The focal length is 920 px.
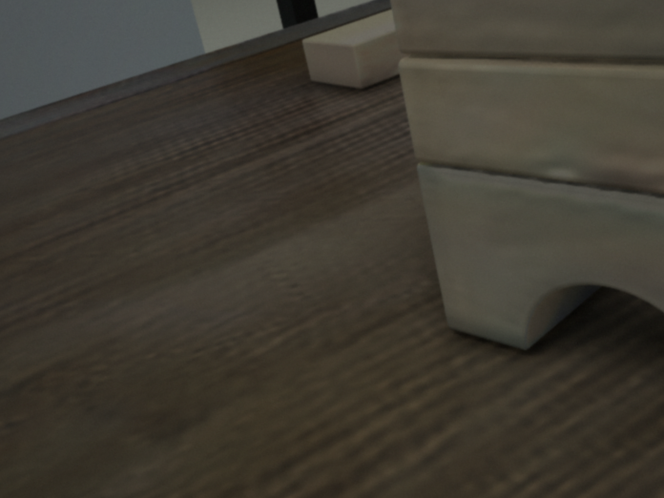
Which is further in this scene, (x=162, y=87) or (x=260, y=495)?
(x=162, y=87)

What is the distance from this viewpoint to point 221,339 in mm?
162

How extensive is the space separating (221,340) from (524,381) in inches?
2.22

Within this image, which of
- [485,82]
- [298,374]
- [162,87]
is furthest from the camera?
[162,87]

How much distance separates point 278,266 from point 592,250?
81mm

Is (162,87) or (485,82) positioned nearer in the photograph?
(485,82)

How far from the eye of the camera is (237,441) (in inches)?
5.22

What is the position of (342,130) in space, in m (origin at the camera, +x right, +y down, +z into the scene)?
(0.003, -0.034, 0.259)

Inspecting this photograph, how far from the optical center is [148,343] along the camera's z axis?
0.166 m

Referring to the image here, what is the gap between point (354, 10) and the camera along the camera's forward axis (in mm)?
445

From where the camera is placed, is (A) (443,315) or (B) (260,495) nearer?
(B) (260,495)

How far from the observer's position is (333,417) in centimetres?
13.2

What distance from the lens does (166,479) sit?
12.8cm

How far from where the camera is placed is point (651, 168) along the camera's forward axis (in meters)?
0.105

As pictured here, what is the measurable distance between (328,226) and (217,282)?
0.093 ft

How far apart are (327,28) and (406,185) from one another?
224mm

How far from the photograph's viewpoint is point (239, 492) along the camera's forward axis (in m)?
0.122

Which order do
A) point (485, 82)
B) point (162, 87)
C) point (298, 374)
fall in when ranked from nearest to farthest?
1. point (485, 82)
2. point (298, 374)
3. point (162, 87)

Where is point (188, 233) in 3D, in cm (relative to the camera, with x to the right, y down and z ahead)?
(-3.3, -0.4, 21.2)

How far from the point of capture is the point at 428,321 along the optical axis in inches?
5.96

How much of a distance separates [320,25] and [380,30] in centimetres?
13.4

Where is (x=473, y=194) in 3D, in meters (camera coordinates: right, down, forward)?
(0.020, -0.008, 0.129)
